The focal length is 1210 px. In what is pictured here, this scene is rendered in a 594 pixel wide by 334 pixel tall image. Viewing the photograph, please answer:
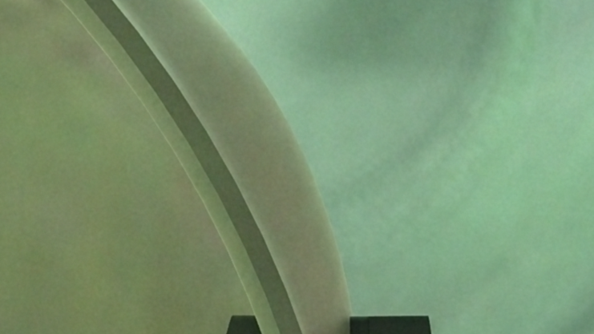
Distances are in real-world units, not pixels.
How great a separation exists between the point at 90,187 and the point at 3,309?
2.3 cm

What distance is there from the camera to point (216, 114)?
0.087m

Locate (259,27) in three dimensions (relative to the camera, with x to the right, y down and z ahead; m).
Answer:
(-0.006, -0.022, 0.195)

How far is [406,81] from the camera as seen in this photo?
0.614 ft

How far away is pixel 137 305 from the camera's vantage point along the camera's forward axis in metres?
0.147

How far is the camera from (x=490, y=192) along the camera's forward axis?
0.584 ft

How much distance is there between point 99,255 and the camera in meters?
0.147

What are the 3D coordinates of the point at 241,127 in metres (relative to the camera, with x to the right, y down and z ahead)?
(-0.004, -0.003, 0.091)

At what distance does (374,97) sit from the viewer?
190 mm

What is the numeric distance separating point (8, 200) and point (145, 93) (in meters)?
0.076

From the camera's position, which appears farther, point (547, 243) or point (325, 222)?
point (547, 243)

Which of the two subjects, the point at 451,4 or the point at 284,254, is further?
the point at 451,4

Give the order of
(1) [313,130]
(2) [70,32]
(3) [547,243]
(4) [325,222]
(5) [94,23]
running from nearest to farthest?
(5) [94,23], (4) [325,222], (2) [70,32], (3) [547,243], (1) [313,130]

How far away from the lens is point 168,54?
85 millimetres

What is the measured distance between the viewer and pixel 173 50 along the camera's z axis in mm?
87

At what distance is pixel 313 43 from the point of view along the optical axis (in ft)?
0.629

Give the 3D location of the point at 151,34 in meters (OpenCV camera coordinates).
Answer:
(-0.010, -0.009, 0.085)

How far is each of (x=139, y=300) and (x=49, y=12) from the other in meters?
0.036

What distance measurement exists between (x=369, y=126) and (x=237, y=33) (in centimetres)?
2.6

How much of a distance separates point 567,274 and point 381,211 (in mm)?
34

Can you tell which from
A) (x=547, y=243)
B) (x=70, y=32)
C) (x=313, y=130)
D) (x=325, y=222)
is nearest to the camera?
(x=325, y=222)

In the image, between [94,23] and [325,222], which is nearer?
[94,23]

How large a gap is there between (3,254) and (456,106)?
71 millimetres
